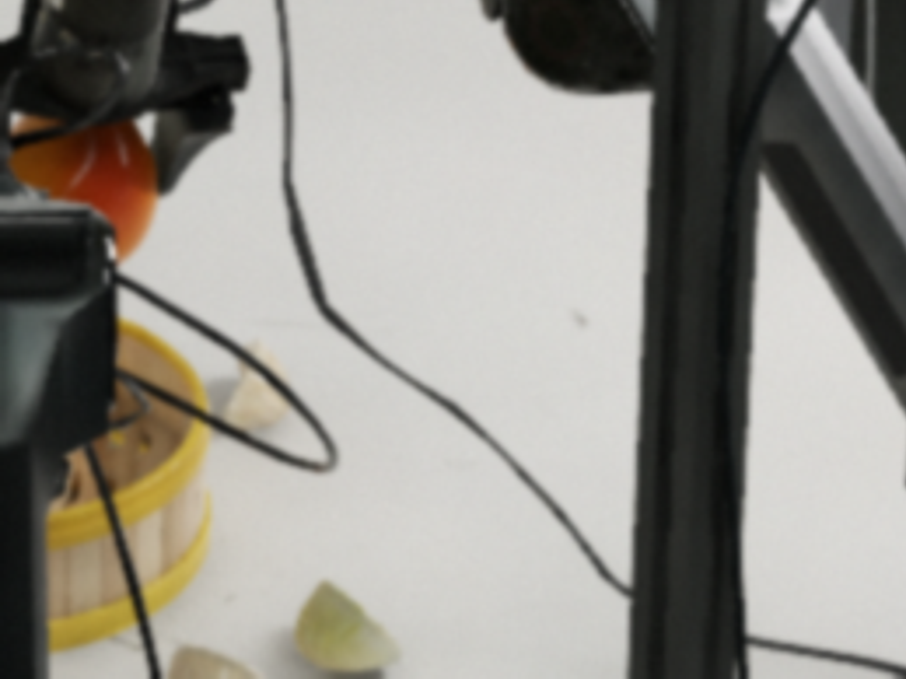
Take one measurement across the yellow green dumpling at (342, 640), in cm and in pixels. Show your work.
True size ≈ 4.3 cm
Edges: (304, 602), (370, 668)
Size in the image = √((370 - 304)² + (668 - 602)²) = 93 px
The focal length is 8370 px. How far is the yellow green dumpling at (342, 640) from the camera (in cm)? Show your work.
Depth = focal length × true size / size in the image = 8370 × 4.3 / 93 = 387.0 cm
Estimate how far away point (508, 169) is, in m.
4.072
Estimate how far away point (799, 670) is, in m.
3.667
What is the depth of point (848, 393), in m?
3.894
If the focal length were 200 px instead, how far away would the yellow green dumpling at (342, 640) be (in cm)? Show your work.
Depth = focal length × true size / size in the image = 200 × 4.3 / 93 = 9.2 cm
